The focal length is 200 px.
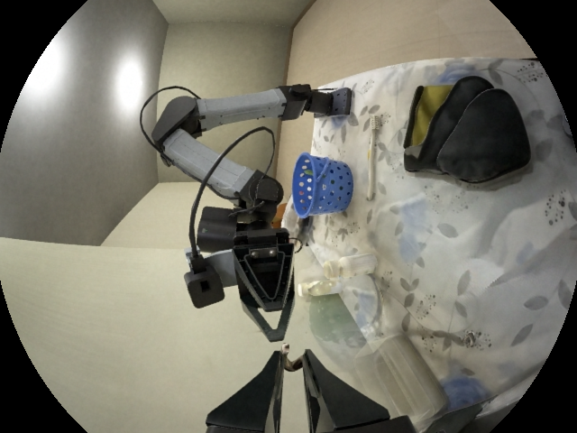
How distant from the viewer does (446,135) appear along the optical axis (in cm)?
18.2

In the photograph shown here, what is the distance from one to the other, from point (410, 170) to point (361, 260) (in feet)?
0.58

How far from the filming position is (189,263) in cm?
21.9

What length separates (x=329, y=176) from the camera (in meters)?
0.41

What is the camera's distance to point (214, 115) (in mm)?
362

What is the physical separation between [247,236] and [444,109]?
0.29 meters

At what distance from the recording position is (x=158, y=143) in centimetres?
29.4

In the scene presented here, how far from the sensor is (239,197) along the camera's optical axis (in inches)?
12.50

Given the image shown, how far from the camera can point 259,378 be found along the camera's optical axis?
7.4cm

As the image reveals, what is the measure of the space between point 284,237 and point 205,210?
5.84 inches

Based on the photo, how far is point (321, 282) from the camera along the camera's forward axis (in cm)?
46.7

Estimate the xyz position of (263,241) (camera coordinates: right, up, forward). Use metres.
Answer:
(-0.027, -0.027, 0.219)

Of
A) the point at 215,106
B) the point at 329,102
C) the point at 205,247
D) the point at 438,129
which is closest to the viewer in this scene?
the point at 438,129

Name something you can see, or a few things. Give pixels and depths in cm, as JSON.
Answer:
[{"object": "clear plastic container", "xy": [406, 382], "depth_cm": 18.4}, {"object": "short white bottle", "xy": [361, 265], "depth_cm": 33.9}, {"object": "blue basket", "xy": [325, 165], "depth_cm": 40.3}]

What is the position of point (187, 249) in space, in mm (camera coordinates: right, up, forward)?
(-129, -42, 236)

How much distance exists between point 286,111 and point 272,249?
361 millimetres

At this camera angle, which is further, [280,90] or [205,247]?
[280,90]

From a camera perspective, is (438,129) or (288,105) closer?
(438,129)
